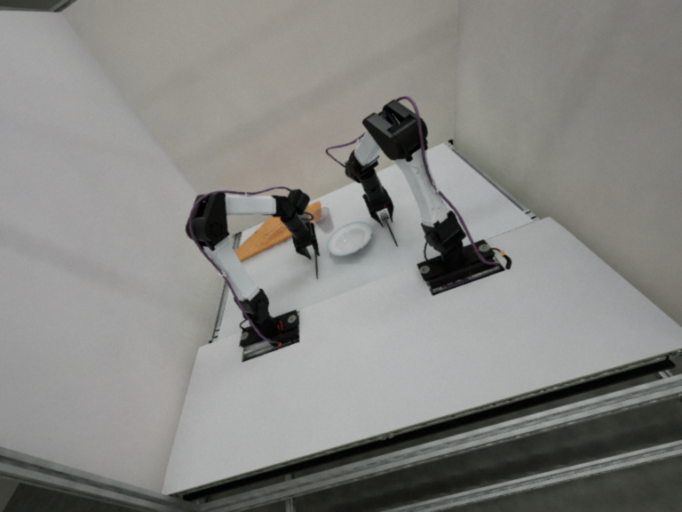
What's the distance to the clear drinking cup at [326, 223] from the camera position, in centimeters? The depth is 121.4 centimeters.
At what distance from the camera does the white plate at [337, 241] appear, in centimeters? Its depth is about 115.9 centimeters.
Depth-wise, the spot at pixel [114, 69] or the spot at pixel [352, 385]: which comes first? The spot at pixel [352, 385] is nearer the lens.
